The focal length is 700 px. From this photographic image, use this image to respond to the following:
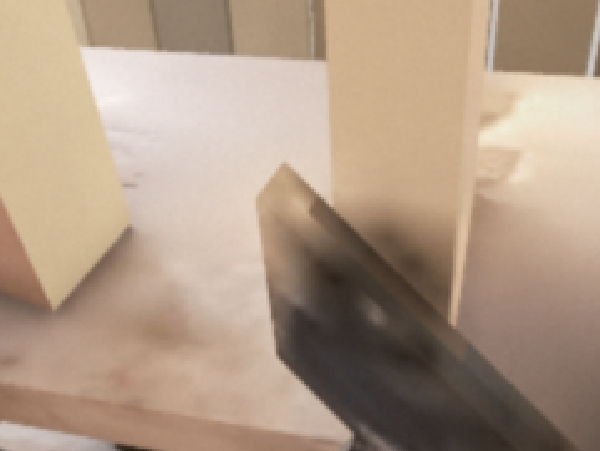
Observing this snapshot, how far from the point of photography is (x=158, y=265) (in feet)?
1.120

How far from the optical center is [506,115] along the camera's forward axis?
438mm

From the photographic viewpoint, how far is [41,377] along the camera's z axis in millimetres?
291

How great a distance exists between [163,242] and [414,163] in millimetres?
194

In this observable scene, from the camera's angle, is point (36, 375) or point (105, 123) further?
point (105, 123)

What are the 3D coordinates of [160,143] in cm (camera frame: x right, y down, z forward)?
(-8.4, -5.2, 43.4)

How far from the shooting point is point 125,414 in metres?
0.281

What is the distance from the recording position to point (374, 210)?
205 mm

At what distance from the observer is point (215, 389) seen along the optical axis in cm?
28.0

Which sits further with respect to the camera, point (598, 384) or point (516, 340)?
point (516, 340)

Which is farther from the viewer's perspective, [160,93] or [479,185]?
[160,93]

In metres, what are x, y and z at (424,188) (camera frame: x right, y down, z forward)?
(0.035, -0.011, 0.193)

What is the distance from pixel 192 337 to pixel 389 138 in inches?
5.93

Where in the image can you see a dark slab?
(367, 320)

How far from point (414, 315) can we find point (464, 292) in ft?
0.358

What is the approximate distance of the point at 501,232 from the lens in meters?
0.344

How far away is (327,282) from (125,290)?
0.155m

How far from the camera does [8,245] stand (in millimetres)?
301
